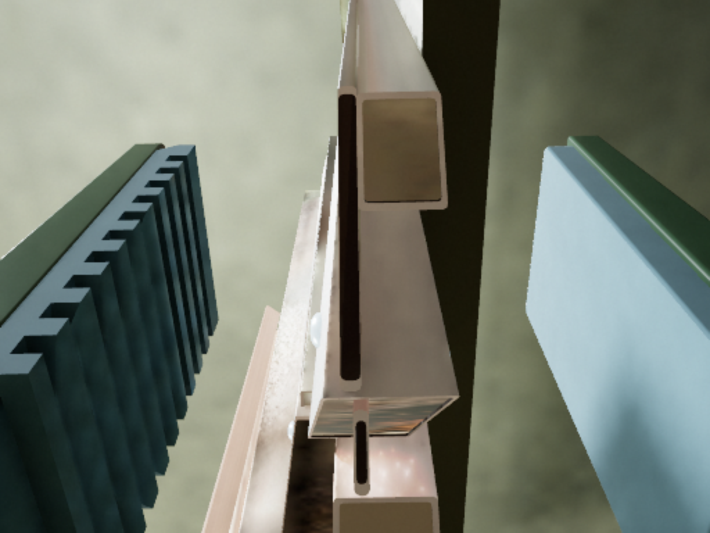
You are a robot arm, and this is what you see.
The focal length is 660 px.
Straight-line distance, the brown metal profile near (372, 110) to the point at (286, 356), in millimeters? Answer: 281
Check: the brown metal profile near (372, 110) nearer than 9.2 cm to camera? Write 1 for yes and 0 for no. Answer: 0
